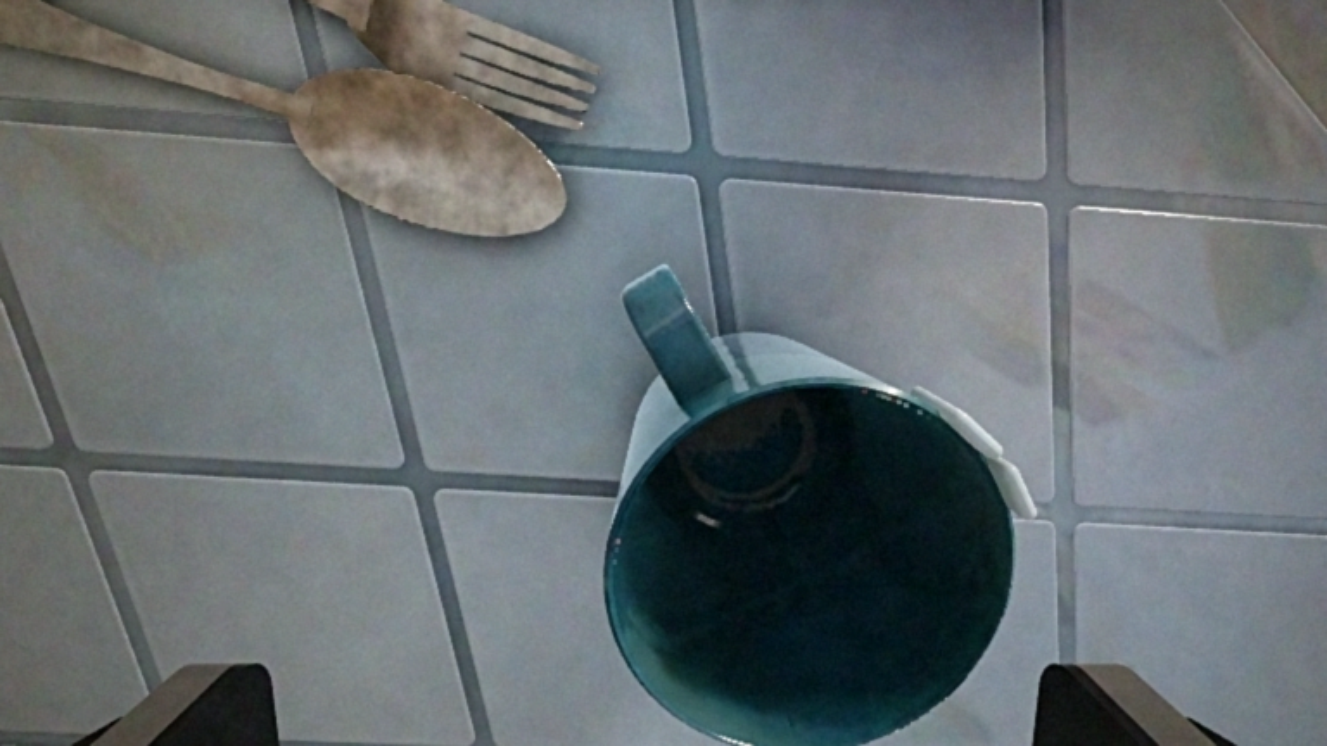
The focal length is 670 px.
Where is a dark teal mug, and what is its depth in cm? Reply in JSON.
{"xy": [876, 603], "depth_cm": 17.2}
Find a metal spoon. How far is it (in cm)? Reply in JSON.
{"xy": [444, 182], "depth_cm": 20.2}
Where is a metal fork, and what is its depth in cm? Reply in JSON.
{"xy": [436, 50], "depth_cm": 19.6}
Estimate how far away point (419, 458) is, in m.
0.226
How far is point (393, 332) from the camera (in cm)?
21.6
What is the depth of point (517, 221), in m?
0.199
